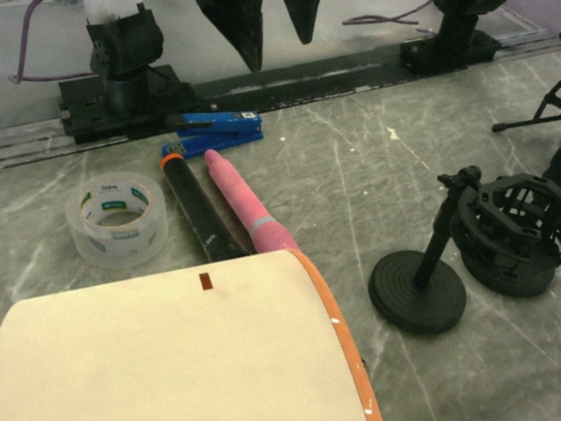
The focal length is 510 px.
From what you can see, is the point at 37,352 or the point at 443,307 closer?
the point at 37,352

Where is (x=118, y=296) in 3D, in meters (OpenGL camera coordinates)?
(-0.089, -0.047, -0.281)

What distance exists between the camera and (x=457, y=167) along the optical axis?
0.762 meters

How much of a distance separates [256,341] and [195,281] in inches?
2.33

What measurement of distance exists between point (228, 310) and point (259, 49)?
0.298 metres

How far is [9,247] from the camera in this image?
60.3cm

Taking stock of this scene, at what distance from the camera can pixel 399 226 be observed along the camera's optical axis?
0.669 m

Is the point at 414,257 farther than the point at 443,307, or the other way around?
the point at 414,257

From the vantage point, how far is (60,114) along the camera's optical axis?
2.434ft

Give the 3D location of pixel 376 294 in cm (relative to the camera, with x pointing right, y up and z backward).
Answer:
(10.7, -9.3, -57.1)

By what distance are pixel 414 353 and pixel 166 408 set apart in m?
0.372

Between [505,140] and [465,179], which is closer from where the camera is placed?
[465,179]

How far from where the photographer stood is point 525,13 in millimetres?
1170

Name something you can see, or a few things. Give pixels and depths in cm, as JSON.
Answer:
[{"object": "black tripod stand", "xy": [555, 100], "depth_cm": 79.4}, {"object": "pink microphone", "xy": [261, 225], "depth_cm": 59.9}, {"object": "clear tape roll", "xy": [97, 205], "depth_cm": 62.6}, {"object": "black microphone", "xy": [193, 202], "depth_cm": 62.3}]

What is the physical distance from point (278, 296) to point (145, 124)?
56.7 centimetres

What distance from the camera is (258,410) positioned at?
228mm

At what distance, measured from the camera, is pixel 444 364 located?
532 millimetres

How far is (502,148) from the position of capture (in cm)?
80.4
